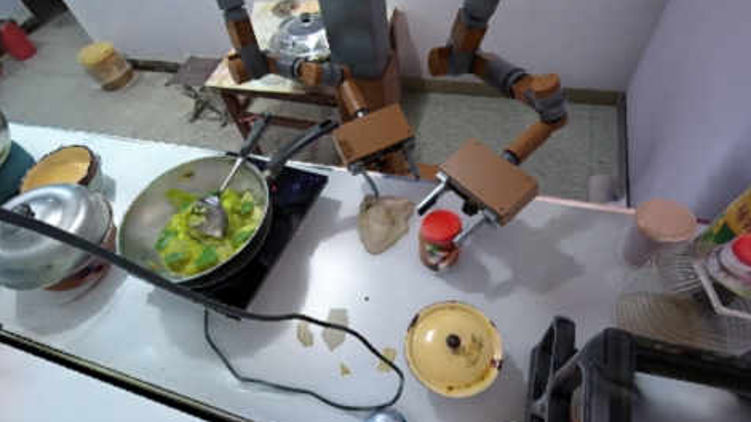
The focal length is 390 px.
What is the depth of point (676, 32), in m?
1.446
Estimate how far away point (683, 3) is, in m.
1.437
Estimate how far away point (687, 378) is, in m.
0.324
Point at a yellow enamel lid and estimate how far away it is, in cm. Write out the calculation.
Position in the image: (462, 334)
Opposite edges: (403, 349), (502, 349)
Size in pixels = 502 − 403 = 99 px
Real size ≈ 15.6 cm
Depth = focal length × real size / size in pixels = 390 × 15.6 / 99 = 61.5 cm
